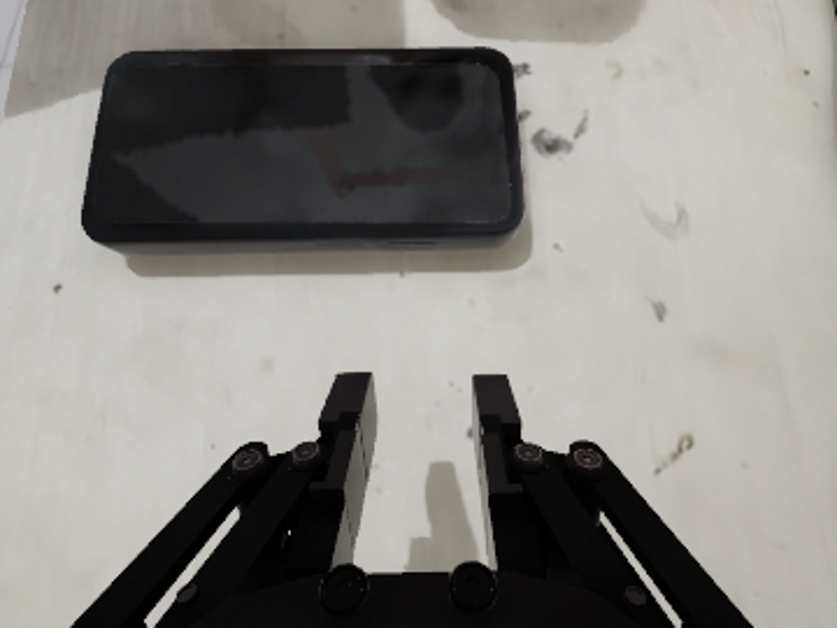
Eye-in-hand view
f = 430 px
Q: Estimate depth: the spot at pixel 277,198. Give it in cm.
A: 15.9
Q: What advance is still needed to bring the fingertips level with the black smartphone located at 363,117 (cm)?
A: 9.3
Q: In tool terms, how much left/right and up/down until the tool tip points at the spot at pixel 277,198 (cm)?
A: left: 5.5; up: 3.4
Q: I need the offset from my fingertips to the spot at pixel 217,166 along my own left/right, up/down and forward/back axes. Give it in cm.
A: left: 7.9; up: 4.4; forward: 8.1
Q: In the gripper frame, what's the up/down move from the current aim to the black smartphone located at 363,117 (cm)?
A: up: 6.0
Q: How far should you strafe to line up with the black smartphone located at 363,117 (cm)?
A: left: 2.4
